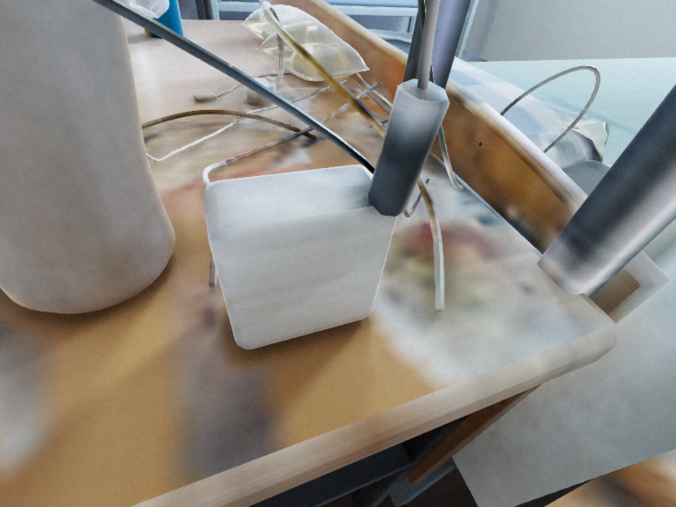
* **closer to camera (the charger cord @ (157,121) vs the thin cord @ (299,50)):** The thin cord.
* **distance camera to the spot at (84,292):** 119 mm.
* **the white power adapter @ (272,277) camera distance:** 98 mm.
* **nearer to lens (the spot at (294,335) / the white cord @ (210,167)):** The spot at (294,335).
* **dist the white power adapter @ (272,277) to the grey cord @ (230,69):** 56 mm.
* **farther from viewpoint the spot at (268,326) vs the grey cord @ (230,69):** The spot at (268,326).
